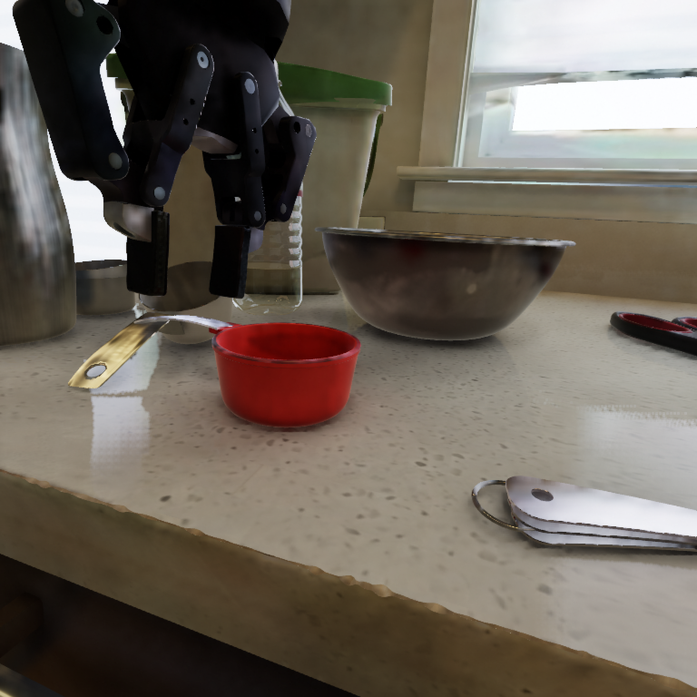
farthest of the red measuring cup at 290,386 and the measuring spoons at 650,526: The red measuring cup
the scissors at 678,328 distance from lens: 14.1 inches
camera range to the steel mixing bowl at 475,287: 10.7 inches
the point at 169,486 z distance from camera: 5.2 inches
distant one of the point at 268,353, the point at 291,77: The point at 291,77
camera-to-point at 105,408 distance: 7.2 inches
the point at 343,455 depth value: 6.2 inches
